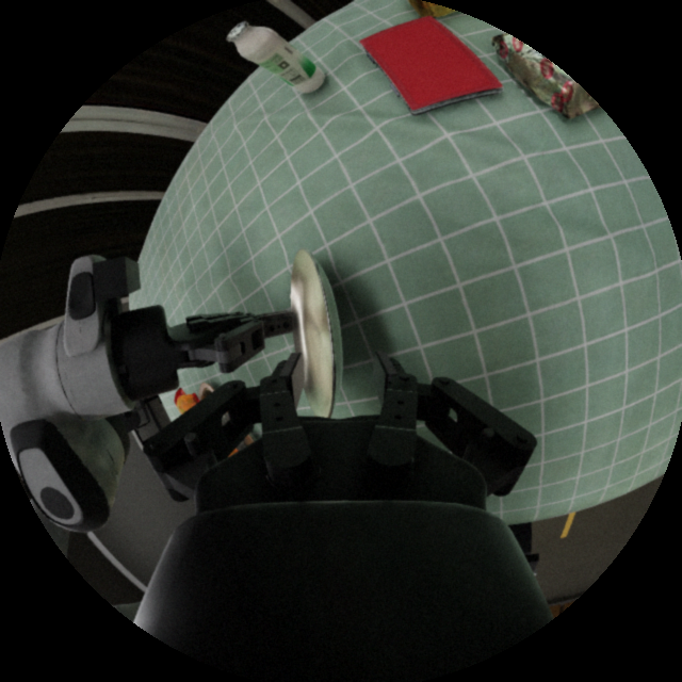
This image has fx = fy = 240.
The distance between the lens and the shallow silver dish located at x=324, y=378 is 206 mm.
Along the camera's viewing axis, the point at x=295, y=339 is 257 mm out.
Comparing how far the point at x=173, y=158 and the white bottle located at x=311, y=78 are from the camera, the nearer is the white bottle located at x=311, y=78.
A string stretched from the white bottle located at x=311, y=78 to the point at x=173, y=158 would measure 592 mm.
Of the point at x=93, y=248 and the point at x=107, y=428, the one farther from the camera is the point at x=93, y=248.
